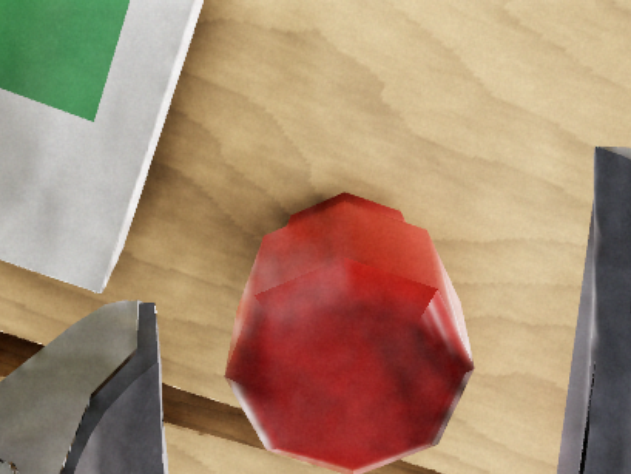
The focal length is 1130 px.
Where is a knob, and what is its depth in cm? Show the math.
Location: (360, 375)
Endpoints: (240, 299), (470, 375)
Size in pixels = √((470 − 240)² + (375 − 299)²) = 242 px
Actual size ≈ 2.4 cm
Distance from the camera = focal length × actual size ÷ size in pixels = 1130 × 2.4 ÷ 242 = 11.2 cm
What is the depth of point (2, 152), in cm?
11.6
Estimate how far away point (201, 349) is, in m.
0.14
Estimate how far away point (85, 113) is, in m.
0.11
